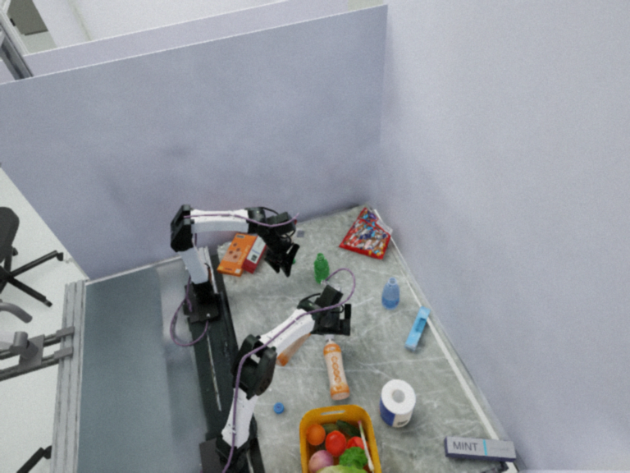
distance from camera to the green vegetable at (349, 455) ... 1.2 m
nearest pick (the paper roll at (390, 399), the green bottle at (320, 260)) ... the paper roll
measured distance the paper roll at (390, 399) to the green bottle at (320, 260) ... 0.5 m
